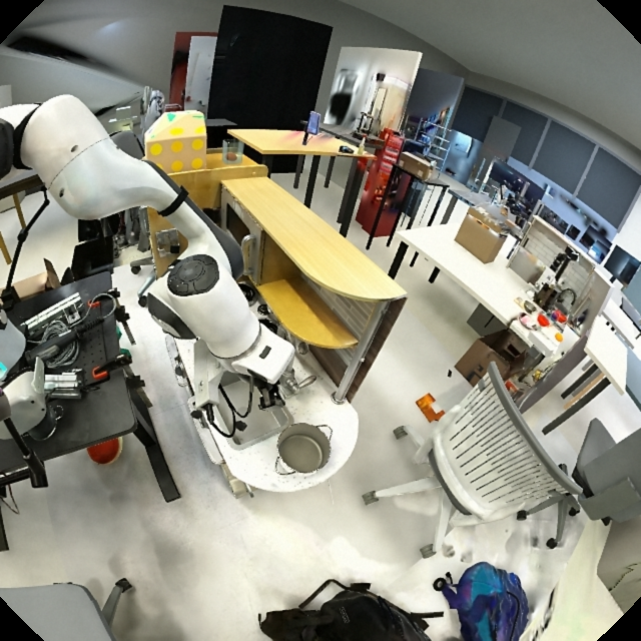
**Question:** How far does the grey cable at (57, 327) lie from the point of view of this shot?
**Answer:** roughly 561 millimeters

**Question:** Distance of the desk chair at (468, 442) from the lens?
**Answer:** roughly 782 millimeters

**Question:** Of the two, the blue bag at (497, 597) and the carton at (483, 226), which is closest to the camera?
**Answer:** the blue bag

